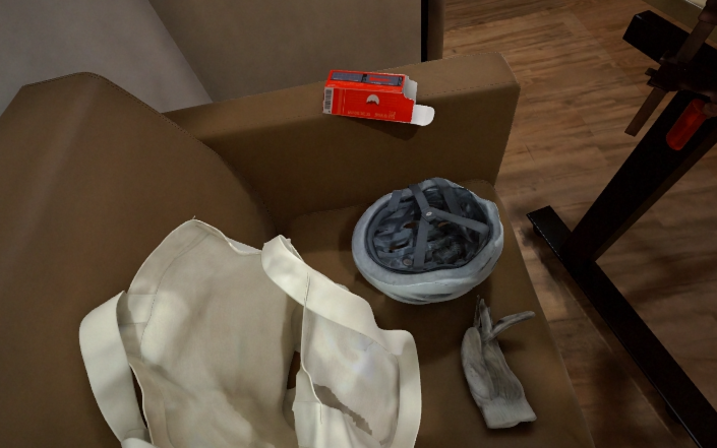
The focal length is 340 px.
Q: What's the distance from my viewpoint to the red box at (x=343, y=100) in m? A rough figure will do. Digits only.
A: 0.56
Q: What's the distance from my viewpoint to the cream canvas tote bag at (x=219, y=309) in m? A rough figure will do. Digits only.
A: 0.47
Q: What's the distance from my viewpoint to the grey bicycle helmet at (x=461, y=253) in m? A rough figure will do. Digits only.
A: 0.61
